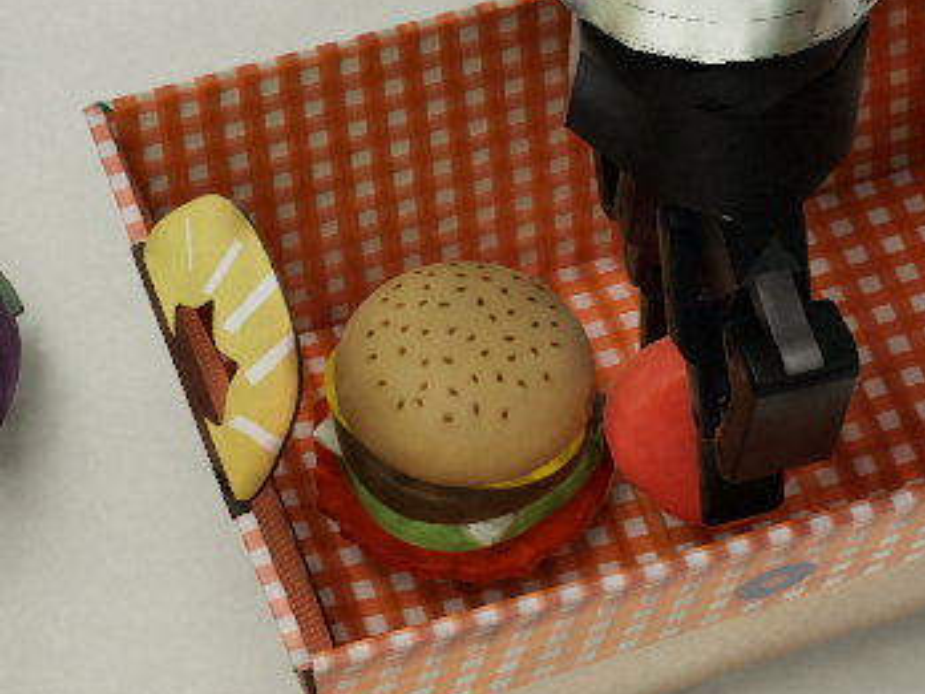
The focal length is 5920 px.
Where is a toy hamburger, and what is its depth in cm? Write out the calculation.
Position in the image: (429, 424)
Opposite edges: (463, 260), (463, 582)
Span in pixels = 582 - 260 = 322 px
Actual span ≈ 8.1 cm
Distance = focal length × actual span / span in pixels = 5920 × 8.1 / 322 = 148.9 cm
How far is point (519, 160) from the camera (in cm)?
154.6
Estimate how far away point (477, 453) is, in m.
1.473
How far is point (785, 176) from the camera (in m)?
1.392
